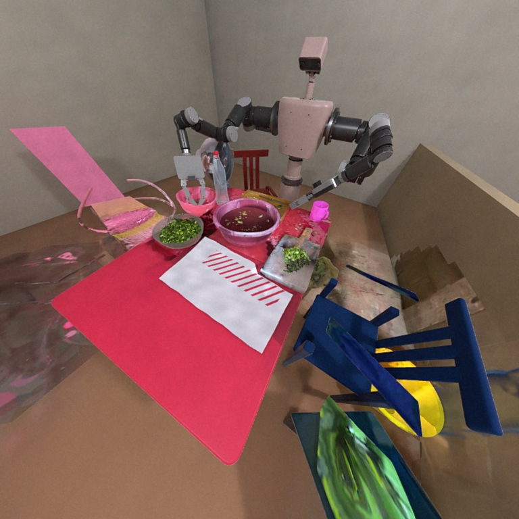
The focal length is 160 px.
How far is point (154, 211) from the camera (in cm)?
154.2
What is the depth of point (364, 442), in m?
0.533
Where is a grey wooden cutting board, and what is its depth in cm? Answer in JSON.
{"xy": [303, 276], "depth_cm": 66.8}
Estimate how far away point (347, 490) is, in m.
0.469
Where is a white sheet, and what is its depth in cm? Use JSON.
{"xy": [242, 295], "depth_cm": 63.6}
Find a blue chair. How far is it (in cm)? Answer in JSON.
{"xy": [354, 343], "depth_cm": 67.9}
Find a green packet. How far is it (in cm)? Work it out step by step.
Pixel: (358, 460)
Opposite edges: (320, 479), (382, 452)
Size in the image = sqrt((382 - 320)^2 + (479 - 452)^2) = 68 px
Actual size ≈ 22.9 cm
Distance from the camera = focal length * actual size / size in the image = 160 * 22.9 / 68 = 53.9 cm
